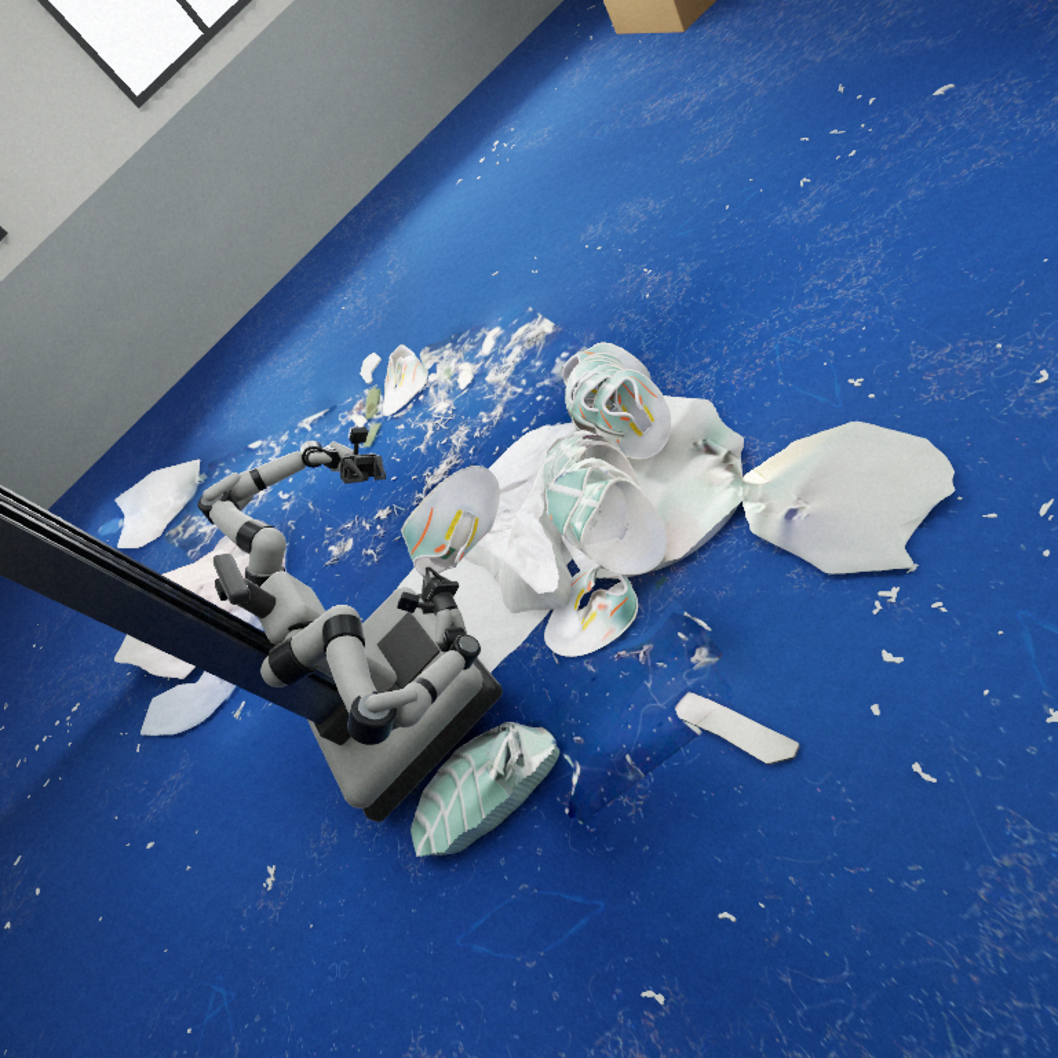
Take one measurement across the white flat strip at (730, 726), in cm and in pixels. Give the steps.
Physical size: about 28.5 cm
Opposite edges: (679, 701), (793, 758)
Size in pixels = sqrt((793 - 679)^2 + (758 - 701)^2) = 127 px
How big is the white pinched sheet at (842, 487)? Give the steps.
Physical size: about 39.2 cm
Opposite edges: (779, 453), (915, 527)
Size in pixels = sqrt((915 - 779)^2 + (527 - 453)^2) = 155 px
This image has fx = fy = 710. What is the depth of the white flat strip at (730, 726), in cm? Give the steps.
Distance from the camera = focal length * physical size / size in pixels = 710 * 28.5 / 127 = 159.3 cm
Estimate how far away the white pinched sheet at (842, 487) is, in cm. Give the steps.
Distance from the camera = focal length * physical size / size in pixels = 710 * 39.2 / 155 = 179.6 cm
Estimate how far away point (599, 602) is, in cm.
187.7
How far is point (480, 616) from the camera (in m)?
2.169
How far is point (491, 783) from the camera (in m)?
1.729
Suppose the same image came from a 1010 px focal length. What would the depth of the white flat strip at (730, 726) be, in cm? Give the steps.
Distance from the camera = focal length * physical size / size in pixels = 1010 * 28.5 / 127 = 226.7 cm
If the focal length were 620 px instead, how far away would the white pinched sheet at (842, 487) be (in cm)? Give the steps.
Distance from the camera = focal length * physical size / size in pixels = 620 * 39.2 / 155 = 156.8 cm
